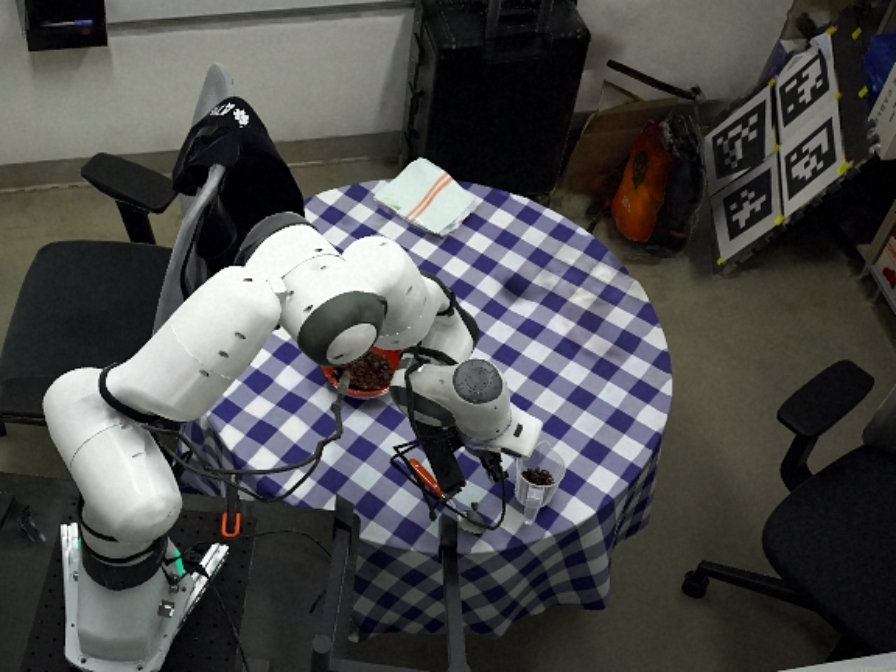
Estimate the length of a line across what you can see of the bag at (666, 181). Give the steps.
True span ≈ 36.6 cm
Edges: (635, 240), (697, 124)
Span in the image = √((697 − 635)² + (240 − 124)²) = 132 px
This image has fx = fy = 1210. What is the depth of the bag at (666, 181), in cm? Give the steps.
Depth = focal length × true span ÷ span in the image = 1210 × 36.6 ÷ 132 = 335.5 cm
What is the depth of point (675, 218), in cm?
332.2
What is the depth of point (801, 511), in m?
2.421
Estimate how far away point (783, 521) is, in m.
2.408
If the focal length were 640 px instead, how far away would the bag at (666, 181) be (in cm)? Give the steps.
Depth = focal length × true span ÷ span in the image = 640 × 36.6 ÷ 132 = 177.5 cm
